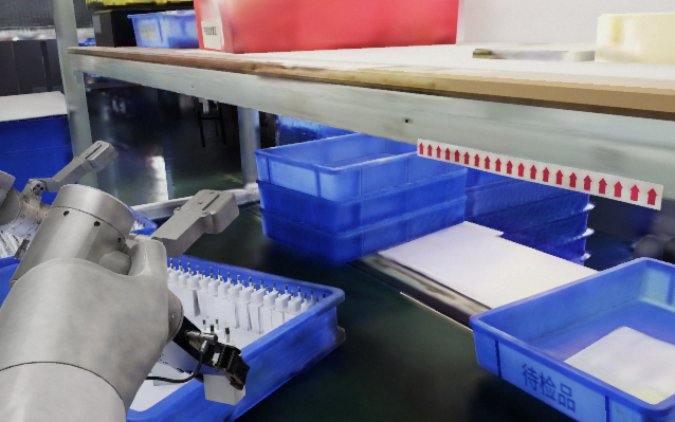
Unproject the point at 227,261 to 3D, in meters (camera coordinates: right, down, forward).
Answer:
(-0.242, 0.112, 1.424)

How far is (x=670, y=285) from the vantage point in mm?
1110

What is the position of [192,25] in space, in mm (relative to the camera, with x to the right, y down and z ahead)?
(-246, -314, 1090)

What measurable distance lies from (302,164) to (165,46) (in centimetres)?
37.2

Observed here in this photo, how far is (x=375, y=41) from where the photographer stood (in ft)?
2.929

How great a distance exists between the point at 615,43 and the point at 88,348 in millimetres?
420

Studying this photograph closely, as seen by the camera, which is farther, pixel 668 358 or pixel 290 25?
pixel 668 358

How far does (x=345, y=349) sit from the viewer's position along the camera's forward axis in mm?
1026

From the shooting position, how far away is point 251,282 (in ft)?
3.507

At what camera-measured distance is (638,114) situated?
1.073 ft

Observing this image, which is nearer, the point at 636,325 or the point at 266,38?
the point at 266,38

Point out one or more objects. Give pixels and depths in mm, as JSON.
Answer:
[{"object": "stacked blue tray", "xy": [435, 188], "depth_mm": 1513}, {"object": "blue crate", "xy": [536, 355], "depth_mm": 823}]

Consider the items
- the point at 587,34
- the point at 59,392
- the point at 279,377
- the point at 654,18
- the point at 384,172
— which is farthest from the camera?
the point at 384,172

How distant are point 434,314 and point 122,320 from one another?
83.8 cm

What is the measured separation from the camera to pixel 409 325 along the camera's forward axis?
110.2 centimetres

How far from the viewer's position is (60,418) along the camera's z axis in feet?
0.896

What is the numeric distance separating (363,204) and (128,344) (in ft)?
3.372

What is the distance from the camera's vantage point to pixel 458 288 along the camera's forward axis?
4.000 ft
